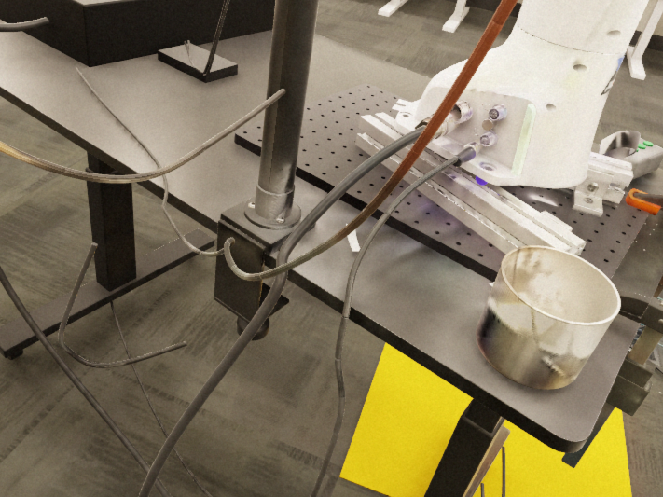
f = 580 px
### How distant is the open cylindrical container near (554, 308) from the thick cable near (19, 154) in centimetres?
43.5 centimeters.

### What's the depth to the thick cable near (19, 154) in centimetres?
29.4 centimeters.

### Let me know the depth of the open cylindrical container near (554, 308). Answer in centimetres.
51.9 centimeters.

